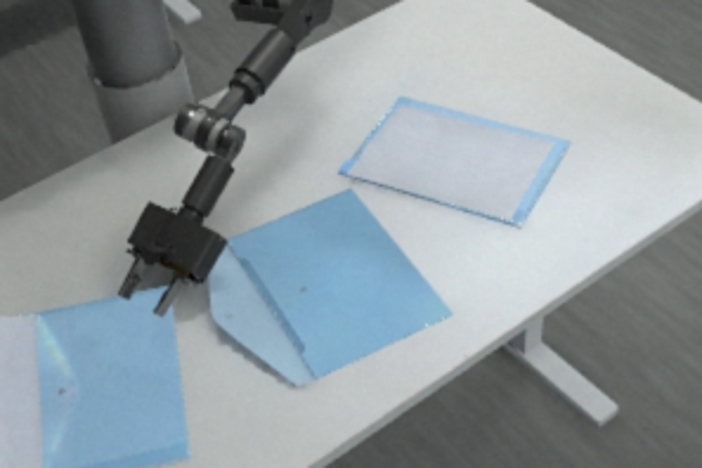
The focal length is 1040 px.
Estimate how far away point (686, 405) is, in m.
2.36
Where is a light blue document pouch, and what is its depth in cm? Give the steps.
Pixel: (320, 263)
Endpoints: (226, 330), (401, 249)
Span in the image = √((401 - 226)² + (330 - 249)²) = 193 px
Physical span ≈ 31.3 cm
Distance from the camera = focal length · physical span / span in the image = 1040 · 31.3 / 193 = 168.7 cm
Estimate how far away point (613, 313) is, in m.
2.55
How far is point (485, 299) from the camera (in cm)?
158.9
